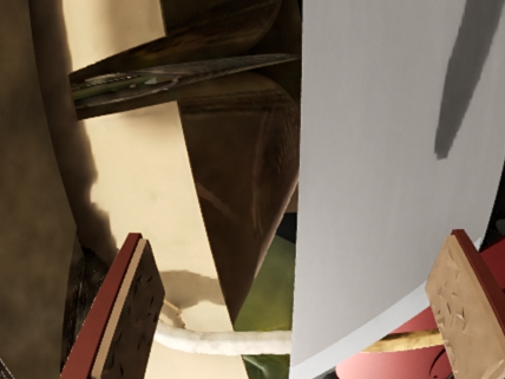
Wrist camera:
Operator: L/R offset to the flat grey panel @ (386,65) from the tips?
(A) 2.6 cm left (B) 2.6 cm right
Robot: B
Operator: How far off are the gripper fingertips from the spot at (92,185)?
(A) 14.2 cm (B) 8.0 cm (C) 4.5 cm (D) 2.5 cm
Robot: A
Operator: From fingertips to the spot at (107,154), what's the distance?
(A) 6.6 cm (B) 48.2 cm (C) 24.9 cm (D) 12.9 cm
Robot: D
